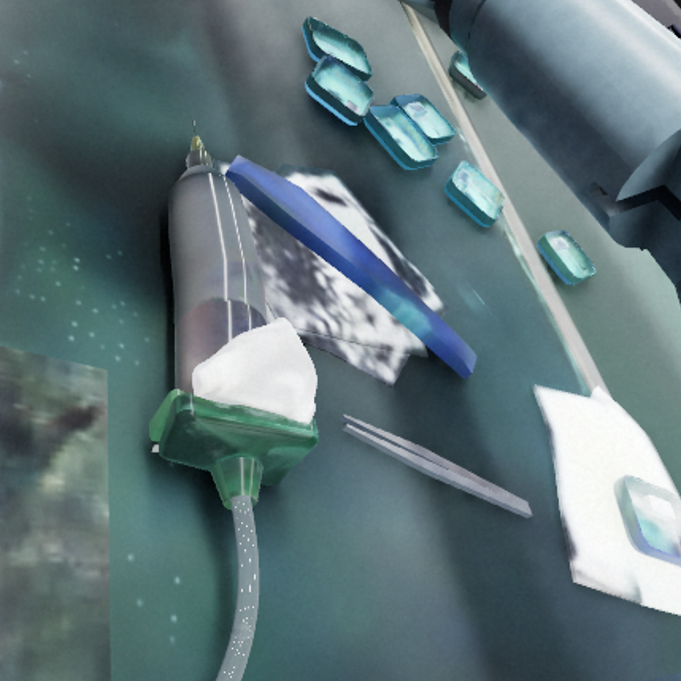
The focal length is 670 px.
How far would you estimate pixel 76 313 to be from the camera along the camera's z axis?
0.664ft

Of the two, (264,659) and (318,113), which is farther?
(318,113)

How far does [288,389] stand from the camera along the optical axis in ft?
0.603

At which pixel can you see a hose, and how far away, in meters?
[237, 650], 0.152 meters

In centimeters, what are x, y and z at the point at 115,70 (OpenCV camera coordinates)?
(-9.6, -11.4, 28.6)

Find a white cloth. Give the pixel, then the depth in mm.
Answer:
[584,477], 308 mm

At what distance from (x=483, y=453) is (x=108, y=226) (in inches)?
6.75

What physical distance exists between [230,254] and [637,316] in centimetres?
35.9

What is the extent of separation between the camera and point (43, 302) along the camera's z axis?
19.8 cm

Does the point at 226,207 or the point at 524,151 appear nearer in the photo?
the point at 226,207

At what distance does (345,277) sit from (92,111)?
120 mm

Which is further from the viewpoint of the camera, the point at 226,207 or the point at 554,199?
the point at 554,199

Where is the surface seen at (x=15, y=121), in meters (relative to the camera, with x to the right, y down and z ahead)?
(-0.114, -0.077, 0.234)

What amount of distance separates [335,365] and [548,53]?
127 millimetres

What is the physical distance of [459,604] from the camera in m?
0.223

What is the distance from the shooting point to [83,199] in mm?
232

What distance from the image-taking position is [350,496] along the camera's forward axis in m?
0.223

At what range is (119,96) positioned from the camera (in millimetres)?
277

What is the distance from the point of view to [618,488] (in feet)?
1.010
